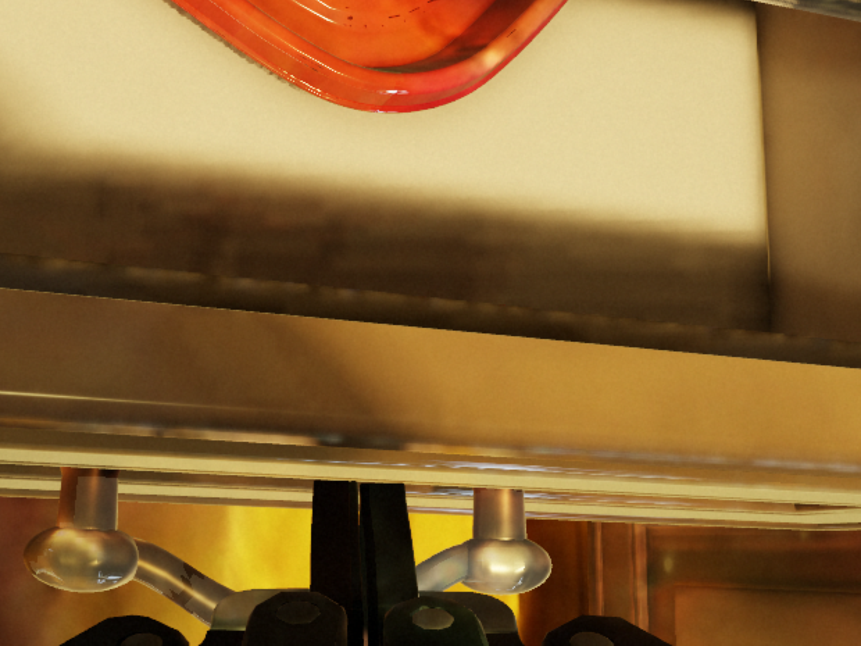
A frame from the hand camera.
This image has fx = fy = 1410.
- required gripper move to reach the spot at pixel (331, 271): Left 0.5 cm, up 1.0 cm, forward 10.6 cm
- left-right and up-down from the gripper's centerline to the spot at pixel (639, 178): Right 7.2 cm, up 2.1 cm
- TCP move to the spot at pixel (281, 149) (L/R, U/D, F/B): Left 1.6 cm, up 3.6 cm, forward 11.5 cm
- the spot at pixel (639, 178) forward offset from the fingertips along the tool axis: 14.8 cm
